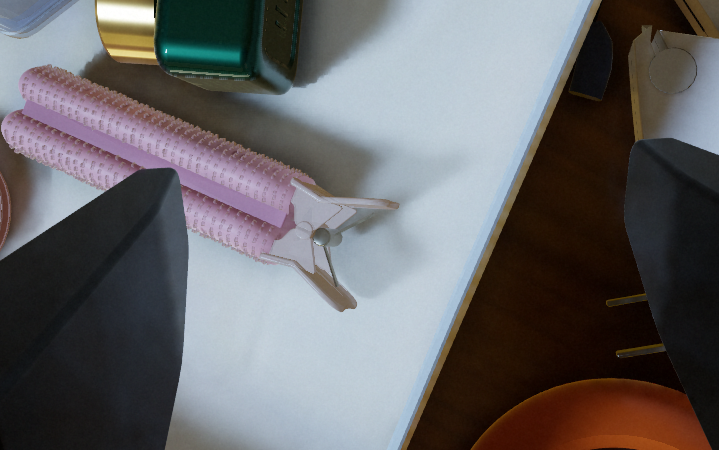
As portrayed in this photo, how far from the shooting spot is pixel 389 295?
267 millimetres

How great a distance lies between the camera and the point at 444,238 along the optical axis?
0.869 feet

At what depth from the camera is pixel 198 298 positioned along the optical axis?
0.912 feet

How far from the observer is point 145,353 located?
0.293ft

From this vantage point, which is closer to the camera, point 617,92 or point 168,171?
point 168,171

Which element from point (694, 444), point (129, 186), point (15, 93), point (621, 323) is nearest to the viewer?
point (129, 186)

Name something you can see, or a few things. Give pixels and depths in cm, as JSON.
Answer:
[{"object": "green square bottle", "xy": [255, 33], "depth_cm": 23.6}, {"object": "pink hair roller clip", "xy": [97, 124], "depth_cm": 25.9}]

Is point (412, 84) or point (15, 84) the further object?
point (15, 84)

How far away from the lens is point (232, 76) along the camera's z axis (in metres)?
0.240

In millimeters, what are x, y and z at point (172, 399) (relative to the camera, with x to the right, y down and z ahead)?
(-18, 17, 98)

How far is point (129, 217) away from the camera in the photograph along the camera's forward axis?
90 mm

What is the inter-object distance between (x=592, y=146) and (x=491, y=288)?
45mm

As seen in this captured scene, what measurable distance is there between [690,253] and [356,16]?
0.621ft

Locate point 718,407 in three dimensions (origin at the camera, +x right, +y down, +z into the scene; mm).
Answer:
(33, 17, 92)

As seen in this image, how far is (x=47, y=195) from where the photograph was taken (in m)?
0.288

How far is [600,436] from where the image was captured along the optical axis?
224mm

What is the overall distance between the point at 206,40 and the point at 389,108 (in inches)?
2.19

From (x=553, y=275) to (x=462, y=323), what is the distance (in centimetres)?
2.7
